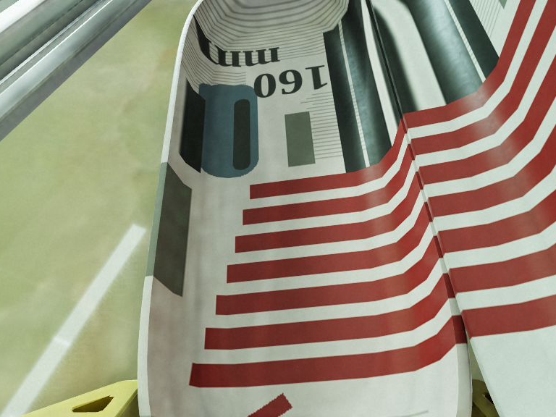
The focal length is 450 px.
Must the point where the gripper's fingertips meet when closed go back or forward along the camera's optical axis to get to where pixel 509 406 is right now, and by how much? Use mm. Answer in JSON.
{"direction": "back", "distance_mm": 27}

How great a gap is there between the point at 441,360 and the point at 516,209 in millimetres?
31

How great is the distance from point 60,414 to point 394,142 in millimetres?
93

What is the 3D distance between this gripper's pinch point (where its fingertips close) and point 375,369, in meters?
0.018

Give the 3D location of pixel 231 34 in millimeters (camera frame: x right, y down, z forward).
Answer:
(-17, -63, 163)

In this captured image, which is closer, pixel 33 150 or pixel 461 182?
pixel 461 182

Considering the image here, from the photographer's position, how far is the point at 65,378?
0.109 m

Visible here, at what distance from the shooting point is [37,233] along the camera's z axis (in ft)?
0.430

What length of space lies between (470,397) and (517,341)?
0.038 feet

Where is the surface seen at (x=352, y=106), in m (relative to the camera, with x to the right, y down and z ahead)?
(0.023, -0.031, 0.137)

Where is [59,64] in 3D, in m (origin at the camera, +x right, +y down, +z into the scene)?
(-0.100, -0.066, 0.204)

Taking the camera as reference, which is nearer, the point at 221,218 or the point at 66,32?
the point at 221,218

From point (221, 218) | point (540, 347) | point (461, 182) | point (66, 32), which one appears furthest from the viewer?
point (66, 32)

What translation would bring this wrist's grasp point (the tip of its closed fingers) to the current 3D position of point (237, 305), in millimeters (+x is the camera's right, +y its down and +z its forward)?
(-13, -17, 14)

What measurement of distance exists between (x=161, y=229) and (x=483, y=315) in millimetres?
68

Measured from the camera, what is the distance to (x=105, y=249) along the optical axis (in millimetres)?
131

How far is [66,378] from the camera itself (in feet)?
0.359

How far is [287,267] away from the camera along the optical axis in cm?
11.1

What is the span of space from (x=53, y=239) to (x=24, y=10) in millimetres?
124

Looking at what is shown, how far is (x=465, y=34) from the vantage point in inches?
4.30

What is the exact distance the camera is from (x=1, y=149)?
0.147 meters

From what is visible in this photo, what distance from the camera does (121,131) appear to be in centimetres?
15.9

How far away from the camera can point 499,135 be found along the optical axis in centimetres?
9.4

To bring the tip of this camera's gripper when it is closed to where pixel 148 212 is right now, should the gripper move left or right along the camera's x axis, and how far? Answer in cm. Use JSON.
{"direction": "left", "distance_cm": 4.4}

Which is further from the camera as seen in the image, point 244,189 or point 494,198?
point 244,189

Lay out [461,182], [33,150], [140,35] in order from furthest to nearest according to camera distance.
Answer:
[140,35] > [33,150] > [461,182]

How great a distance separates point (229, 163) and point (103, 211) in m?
0.043
